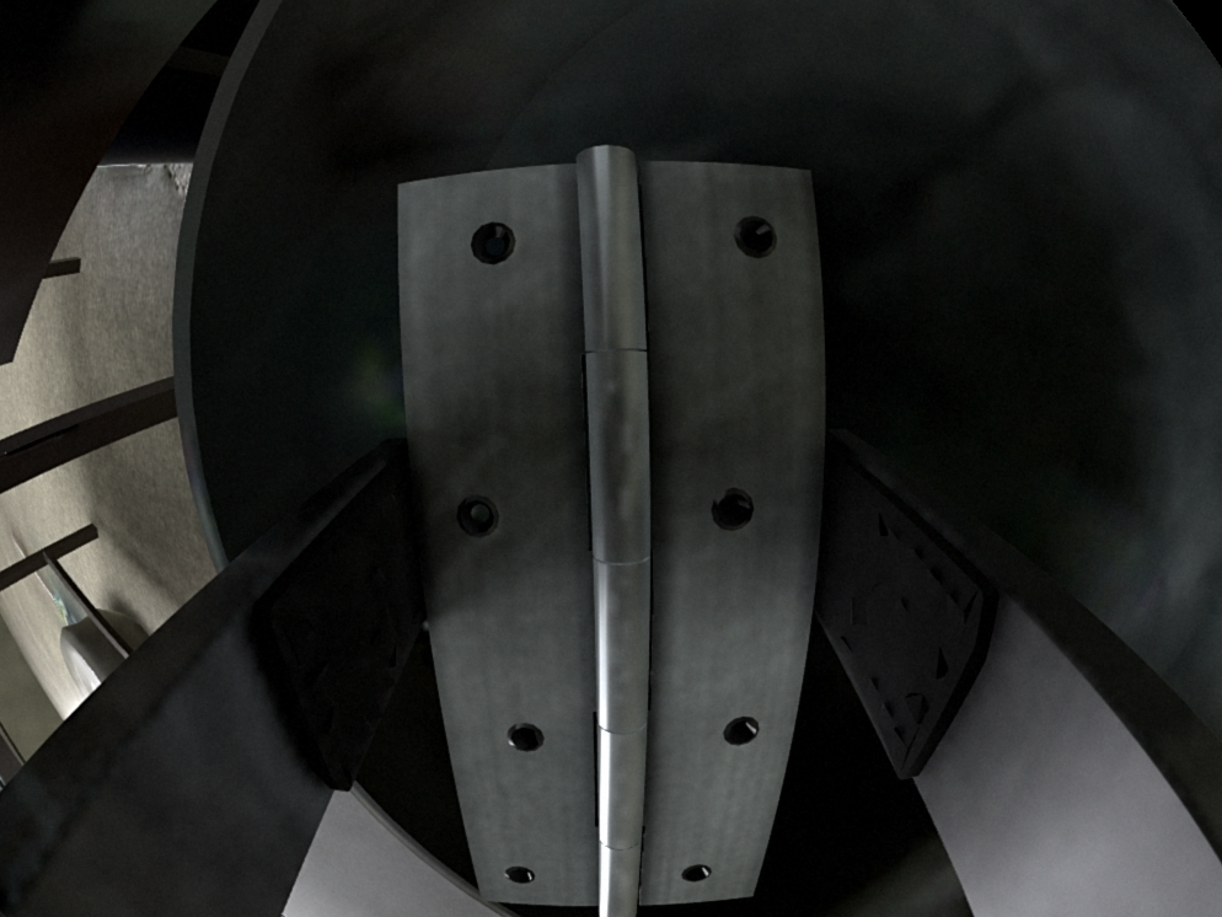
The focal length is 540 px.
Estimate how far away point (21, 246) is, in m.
0.092
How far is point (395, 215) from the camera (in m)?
0.109
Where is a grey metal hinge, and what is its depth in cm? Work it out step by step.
Position in the image: (534, 596)
Edge pixels: (418, 545), (821, 527)
Size in pixels = √((821 − 418)² + (545 − 527)²) = 403 px
Actual size ≈ 5.6 cm
Distance = focal length × actual size / size in pixels = 540 × 5.6 / 403 = 7.5 cm
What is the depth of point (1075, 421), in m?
0.088
